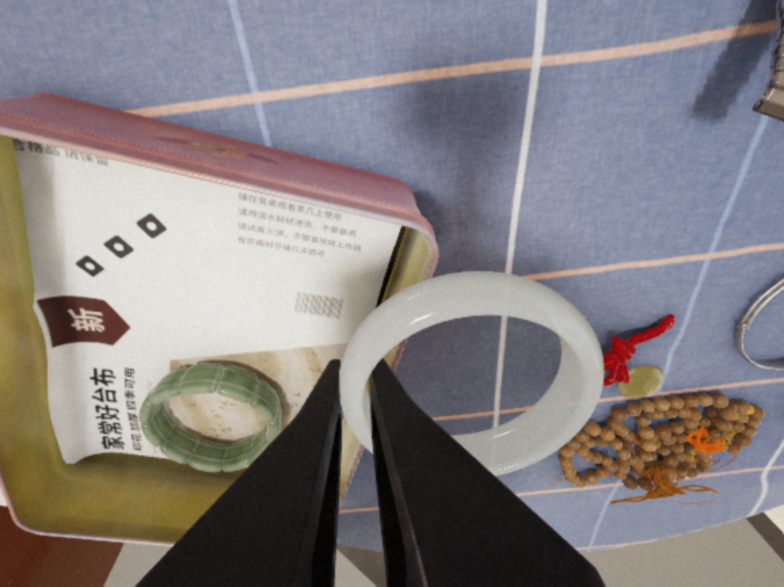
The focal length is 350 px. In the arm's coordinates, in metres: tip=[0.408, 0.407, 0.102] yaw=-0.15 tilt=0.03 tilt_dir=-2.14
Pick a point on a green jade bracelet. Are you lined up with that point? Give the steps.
Green jade bracelet: pixel (259, 391)
Where the gripper would land: (354, 281)
Gap right in the picture ≈ -0.049 m
Gap up in the picture ≈ -0.057 m
Picture right, in the arm's axes = (cos(yaw), sin(yaw)) = (cos(-0.15), sin(-0.15)) = (0.989, -0.149)
Picture up, in the arm's axes = (-sin(yaw), cos(yaw)) = (0.149, 0.989)
Move = gap right × picture right + gap up × picture up = -0.049 × (0.989, -0.149) + (-0.057) × (0.149, 0.989) = (-0.057, -0.049) m
New position = tip + move = (0.408, 0.407) + (-0.057, -0.049) = (0.351, 0.358) m
Distance to move = √((-0.057)² + (-0.049)²) = 0.075 m
Lined up (within 0.02 m)? 0.075 ≥ 0.02, so no
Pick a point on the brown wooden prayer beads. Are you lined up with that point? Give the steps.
Brown wooden prayer beads: pixel (748, 415)
Where the gripper would land: (354, 281)
Gap right in the picture ≈ 0.230 m
Gap up in the picture ≈ -0.098 m
Picture right, in the arm's axes = (cos(yaw), sin(yaw)) = (cos(-0.15), sin(-0.15)) = (0.989, -0.149)
Picture up, in the arm's axes = (-sin(yaw), cos(yaw)) = (0.149, 0.989)
Move = gap right × picture right + gap up × picture up = 0.230 × (0.989, -0.149) + (-0.098) × (0.149, 0.989) = (0.213, -0.131) m
New position = tip + move = (0.408, 0.407) + (0.213, -0.131) = (0.621, 0.276) m
Distance to move = √(0.213² + (-0.131)²) = 0.250 m
Lined up (within 0.02 m)? 0.250 ≥ 0.02, so no
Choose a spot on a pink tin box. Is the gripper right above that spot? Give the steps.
Pink tin box: pixel (87, 498)
Where the gripper would land: (354, 281)
Gap right in the picture ≈ -0.147 m
Gap up in the picture ≈ -0.117 m
Picture right, in the arm's axes = (cos(yaw), sin(yaw)) = (cos(-0.15), sin(-0.15)) = (0.989, -0.149)
Picture up, in the arm's axes = (-sin(yaw), cos(yaw)) = (0.149, 0.989)
Move = gap right × picture right + gap up × picture up = -0.147 × (0.989, -0.149) + (-0.117) × (0.149, 0.989) = (-0.163, -0.094) m
New position = tip + move = (0.408, 0.407) + (-0.163, -0.094) = (0.245, 0.313) m
Distance to move = √((-0.163)² + (-0.094)²) = 0.188 m
Lined up (within 0.02 m)? 0.188 ≥ 0.02, so no
